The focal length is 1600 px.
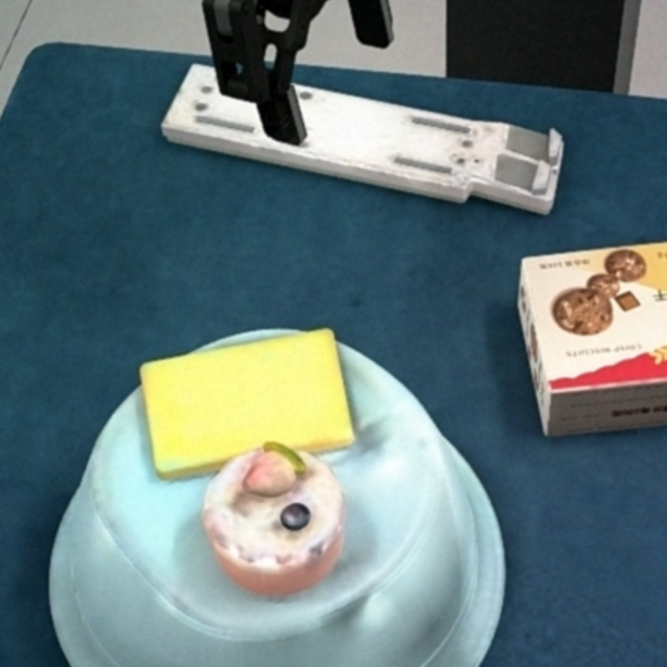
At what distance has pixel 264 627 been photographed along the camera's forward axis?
0.773 metres

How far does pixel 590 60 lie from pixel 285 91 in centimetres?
50.2

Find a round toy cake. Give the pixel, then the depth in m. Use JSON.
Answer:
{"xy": [272, 543], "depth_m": 0.754}

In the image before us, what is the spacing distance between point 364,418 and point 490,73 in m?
0.558

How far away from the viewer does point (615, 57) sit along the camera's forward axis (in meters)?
1.267

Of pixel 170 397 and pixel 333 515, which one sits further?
pixel 170 397

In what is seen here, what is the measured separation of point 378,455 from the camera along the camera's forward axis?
826 millimetres

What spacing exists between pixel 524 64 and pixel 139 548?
2.131 ft

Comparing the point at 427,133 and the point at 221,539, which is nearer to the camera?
the point at 221,539

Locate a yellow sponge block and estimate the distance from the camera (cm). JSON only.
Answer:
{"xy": [202, 406], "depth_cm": 83.5}

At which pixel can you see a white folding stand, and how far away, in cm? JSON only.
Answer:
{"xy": [508, 169], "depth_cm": 104.8}

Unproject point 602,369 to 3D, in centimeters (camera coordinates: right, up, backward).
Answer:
(15.3, -2.0, -91.2)

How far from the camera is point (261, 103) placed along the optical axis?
2.707 feet

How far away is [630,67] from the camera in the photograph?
1.435m

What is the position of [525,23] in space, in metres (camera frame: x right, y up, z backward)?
(0.152, 0.246, -1.266)

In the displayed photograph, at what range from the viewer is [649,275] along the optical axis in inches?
37.45

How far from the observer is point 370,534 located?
0.798 meters

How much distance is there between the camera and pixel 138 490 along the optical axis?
0.821m

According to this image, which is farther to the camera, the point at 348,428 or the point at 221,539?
the point at 348,428

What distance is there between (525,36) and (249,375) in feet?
1.776
